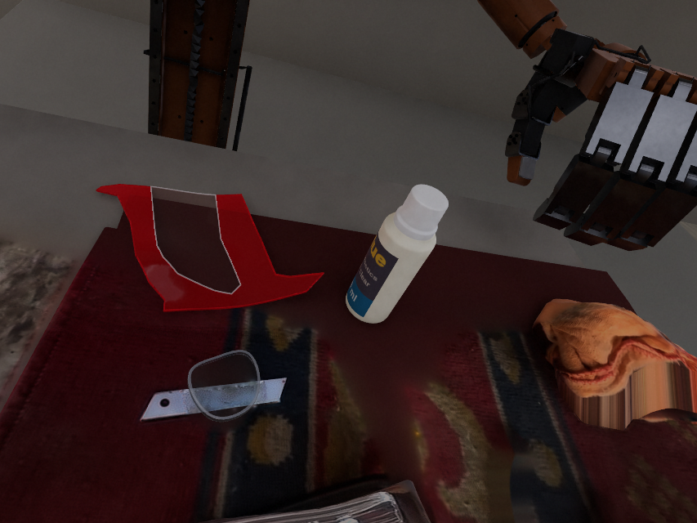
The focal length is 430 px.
**Question:** camera to the white glue bottle near (373, 287) distance pls
**Answer:** roughly 14.8 inches

**Question:** Next: depth of the red plastic cover near (234, 270) minus depth of the spot at pixel (163, 496).
**Answer:** roughly 5.4 inches

**Question:** The spot at pixel (672, 422) and the silver cutter blade near (160, 403): which is further from the camera?
**Answer:** the spot at pixel (672, 422)

